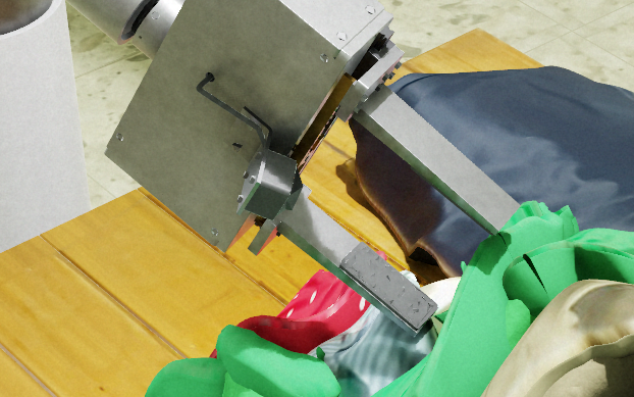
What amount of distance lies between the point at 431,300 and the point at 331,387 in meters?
0.076

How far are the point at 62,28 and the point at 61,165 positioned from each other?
0.136 m

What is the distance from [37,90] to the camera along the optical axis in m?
1.909

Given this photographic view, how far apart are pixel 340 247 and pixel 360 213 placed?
0.677 m

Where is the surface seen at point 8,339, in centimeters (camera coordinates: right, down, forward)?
(-23.8, 10.9, 163.8)

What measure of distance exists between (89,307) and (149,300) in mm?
47

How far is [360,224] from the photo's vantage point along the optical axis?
1.741m

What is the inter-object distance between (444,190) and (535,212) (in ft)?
0.398

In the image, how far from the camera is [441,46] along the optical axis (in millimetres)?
1960

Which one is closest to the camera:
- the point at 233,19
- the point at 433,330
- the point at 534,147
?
the point at 233,19

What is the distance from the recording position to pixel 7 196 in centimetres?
195.4

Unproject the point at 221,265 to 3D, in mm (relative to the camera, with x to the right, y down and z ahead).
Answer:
(-77, 54, 1703)

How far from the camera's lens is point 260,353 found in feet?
3.420

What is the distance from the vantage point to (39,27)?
1880mm

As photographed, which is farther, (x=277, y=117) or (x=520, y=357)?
(x=277, y=117)

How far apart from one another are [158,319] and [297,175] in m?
0.648

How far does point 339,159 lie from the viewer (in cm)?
181.7

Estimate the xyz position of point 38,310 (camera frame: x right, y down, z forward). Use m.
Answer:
(-0.219, 0.088, 1.666)

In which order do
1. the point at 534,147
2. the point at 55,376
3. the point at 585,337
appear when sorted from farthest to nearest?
the point at 534,147, the point at 55,376, the point at 585,337

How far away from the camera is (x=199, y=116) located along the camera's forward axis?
3.436 ft

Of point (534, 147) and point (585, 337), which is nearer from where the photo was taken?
point (585, 337)

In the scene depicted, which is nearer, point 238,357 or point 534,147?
point 238,357

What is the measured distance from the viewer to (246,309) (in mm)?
1656
